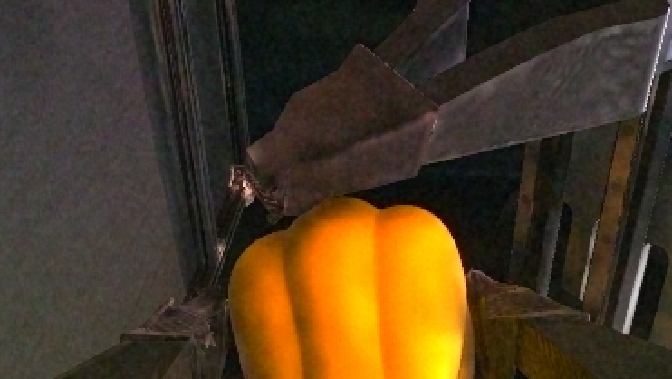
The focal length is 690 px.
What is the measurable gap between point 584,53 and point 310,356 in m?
0.07

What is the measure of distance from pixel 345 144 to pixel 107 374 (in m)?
0.05

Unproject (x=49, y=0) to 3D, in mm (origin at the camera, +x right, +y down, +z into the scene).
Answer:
(-166, -109, 386)

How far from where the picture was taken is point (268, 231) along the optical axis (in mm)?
789

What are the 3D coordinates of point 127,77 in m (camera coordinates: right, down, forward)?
(-0.155, -0.084, 0.503)

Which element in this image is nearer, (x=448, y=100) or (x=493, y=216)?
(x=448, y=100)

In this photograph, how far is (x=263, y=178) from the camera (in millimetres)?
120

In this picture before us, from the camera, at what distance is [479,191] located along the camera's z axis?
0.81 meters

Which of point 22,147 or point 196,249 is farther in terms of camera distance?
point 196,249

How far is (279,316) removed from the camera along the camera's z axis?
12.2 centimetres

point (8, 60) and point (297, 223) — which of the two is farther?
point (8, 60)

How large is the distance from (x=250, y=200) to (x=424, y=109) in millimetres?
729

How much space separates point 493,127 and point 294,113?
0.04 metres

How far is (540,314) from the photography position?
0.404 feet

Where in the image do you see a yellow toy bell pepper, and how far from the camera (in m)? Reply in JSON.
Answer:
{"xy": [374, 320], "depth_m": 0.117}

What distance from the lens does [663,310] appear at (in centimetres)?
20.0

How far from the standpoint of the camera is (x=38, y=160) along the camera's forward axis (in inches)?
15.10

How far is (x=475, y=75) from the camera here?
0.12 metres
